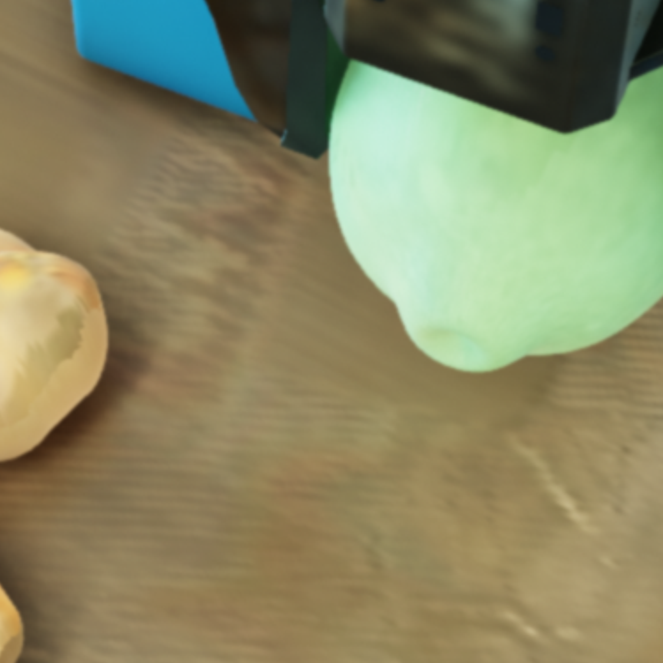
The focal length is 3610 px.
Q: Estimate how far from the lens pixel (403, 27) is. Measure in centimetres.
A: 32.5
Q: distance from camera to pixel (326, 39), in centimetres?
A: 37.3
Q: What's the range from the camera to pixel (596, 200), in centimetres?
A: 36.9
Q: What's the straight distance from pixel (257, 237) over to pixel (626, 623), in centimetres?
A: 6.8
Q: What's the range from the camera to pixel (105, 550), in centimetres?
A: 41.7
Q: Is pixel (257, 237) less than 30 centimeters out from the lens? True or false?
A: false
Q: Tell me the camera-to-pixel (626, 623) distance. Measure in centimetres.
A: 41.2
